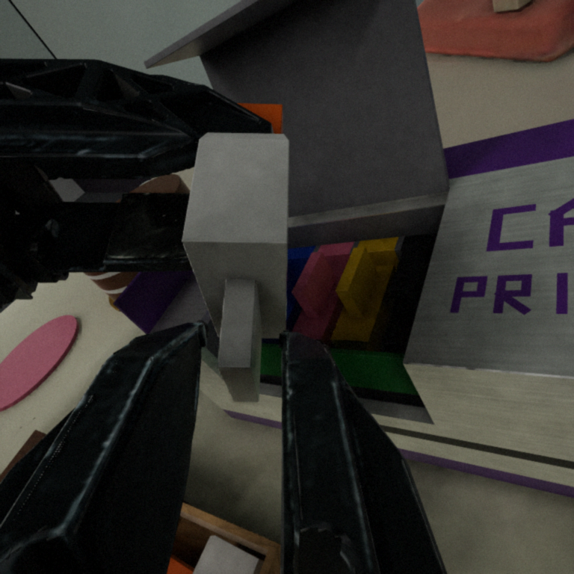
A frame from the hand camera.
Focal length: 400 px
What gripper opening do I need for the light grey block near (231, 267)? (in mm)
18 mm
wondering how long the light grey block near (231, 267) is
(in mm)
54 mm
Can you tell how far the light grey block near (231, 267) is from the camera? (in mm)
75 mm
